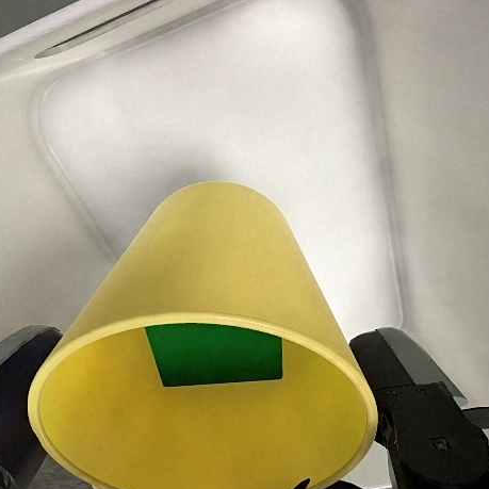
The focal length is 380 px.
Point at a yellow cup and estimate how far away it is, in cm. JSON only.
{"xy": [256, 447], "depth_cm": 11.7}
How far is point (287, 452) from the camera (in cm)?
11.1
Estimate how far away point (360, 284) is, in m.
0.261
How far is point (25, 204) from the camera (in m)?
0.188
